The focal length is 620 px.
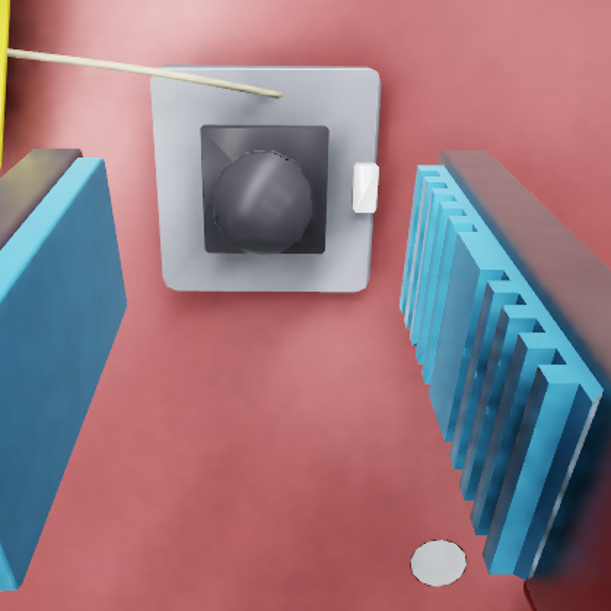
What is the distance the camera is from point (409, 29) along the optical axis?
0.110 meters

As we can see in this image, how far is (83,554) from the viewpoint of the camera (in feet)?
0.447

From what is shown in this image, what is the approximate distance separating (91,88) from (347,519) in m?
0.100

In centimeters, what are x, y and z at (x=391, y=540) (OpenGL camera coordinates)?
(1.9, -5.3, -13.5)

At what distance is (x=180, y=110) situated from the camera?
4.16 inches

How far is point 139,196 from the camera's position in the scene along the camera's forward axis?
0.383 feet

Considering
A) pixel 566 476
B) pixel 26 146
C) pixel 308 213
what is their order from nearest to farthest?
pixel 566 476, pixel 308 213, pixel 26 146

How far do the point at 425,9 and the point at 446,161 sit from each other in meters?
0.046

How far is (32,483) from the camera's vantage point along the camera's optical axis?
5.1 centimetres

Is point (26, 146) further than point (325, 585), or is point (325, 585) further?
point (325, 585)

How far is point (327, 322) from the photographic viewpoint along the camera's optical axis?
12.3 cm

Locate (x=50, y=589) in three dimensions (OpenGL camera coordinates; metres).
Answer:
(-0.060, -0.067, -0.139)

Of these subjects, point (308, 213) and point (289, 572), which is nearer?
point (308, 213)

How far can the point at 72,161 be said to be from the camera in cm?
7.4

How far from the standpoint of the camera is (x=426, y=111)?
113mm

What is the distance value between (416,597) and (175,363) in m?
0.077

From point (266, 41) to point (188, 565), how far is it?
0.110 m
